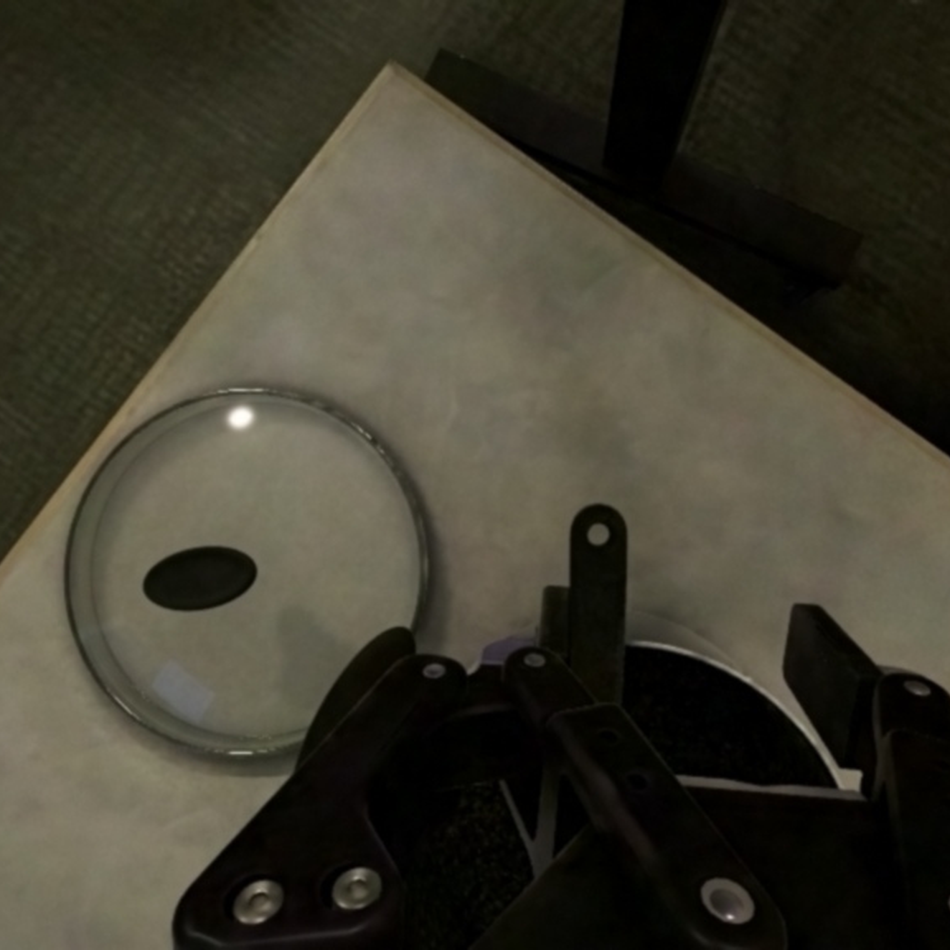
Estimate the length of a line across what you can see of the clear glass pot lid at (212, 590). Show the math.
Actual span ≈ 23.4 cm
Edge pixels: (105, 695), (372, 437)
Apparent span = √((372 − 105)² + (695 − 437)²) = 371 px
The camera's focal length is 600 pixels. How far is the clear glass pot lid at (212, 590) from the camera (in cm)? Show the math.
Depth = focal length × actual span / apparent span = 600 × 23.4 / 371 = 37.8 cm
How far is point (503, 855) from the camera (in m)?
0.384
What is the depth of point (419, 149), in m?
0.414
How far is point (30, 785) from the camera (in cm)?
39.7
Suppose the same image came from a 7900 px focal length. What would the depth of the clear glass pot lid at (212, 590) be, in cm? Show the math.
Depth = focal length × actual span / apparent span = 7900 × 23.4 / 371 = 498.3 cm
